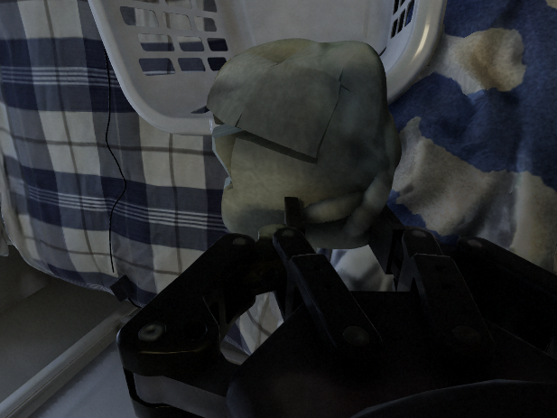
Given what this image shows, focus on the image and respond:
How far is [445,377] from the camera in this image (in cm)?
7.5

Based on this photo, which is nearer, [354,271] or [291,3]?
[354,271]

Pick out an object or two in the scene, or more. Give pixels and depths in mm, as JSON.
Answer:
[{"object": "small pale green cloth", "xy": [328, 91], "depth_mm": 144}, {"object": "small black box", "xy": [120, 292], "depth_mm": 975}]

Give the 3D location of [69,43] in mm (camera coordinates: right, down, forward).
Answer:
(-468, -371, 765)

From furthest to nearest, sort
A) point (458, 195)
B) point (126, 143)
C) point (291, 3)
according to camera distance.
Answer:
point (126, 143) > point (291, 3) > point (458, 195)

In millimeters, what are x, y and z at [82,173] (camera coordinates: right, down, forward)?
(-506, -91, 881)

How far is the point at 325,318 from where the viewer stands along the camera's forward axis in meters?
0.082

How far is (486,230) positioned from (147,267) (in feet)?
2.661

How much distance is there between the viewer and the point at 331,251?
0.391 meters

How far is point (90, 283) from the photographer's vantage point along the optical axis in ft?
3.518

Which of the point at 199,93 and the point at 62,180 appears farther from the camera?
the point at 62,180

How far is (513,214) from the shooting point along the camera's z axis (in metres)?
0.286

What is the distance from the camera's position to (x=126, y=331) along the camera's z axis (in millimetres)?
82

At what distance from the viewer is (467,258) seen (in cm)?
12.4

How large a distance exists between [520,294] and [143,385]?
0.113m

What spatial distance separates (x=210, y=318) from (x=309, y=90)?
0.337ft

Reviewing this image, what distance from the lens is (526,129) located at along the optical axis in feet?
0.914

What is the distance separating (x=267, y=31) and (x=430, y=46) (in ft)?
1.204
